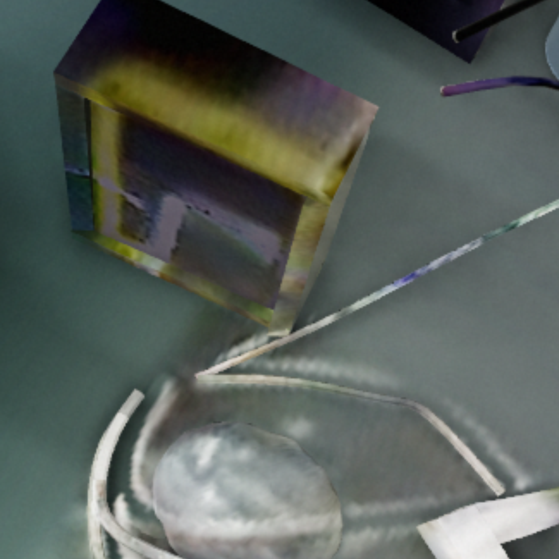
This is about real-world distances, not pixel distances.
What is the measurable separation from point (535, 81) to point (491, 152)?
0.508ft

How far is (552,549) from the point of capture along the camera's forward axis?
1.613 feet

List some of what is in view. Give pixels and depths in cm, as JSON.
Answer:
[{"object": "translucent bag", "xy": [251, 484], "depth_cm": 48.0}, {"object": "white angular block", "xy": [465, 547], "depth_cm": 44.9}]

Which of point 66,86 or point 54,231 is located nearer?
point 66,86

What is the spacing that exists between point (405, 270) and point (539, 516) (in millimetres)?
158

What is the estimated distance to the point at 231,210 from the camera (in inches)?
17.80

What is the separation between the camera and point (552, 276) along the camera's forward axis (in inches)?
21.76

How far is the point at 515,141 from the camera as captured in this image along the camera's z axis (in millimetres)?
584

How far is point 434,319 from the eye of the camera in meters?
0.53

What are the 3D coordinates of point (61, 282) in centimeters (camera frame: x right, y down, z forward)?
(-11.9, 0.2, 51.5)

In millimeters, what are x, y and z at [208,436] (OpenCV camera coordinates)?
(-37, 82, 489)

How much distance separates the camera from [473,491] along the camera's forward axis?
49.8cm

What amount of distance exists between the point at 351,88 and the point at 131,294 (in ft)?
0.62

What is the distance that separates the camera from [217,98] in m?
0.41

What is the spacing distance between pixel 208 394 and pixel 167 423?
2.7 cm

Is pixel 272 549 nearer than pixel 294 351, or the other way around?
pixel 272 549

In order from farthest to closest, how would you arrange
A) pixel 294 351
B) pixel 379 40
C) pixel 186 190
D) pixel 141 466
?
pixel 379 40 > pixel 294 351 > pixel 141 466 > pixel 186 190

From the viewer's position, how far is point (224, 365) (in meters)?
0.50
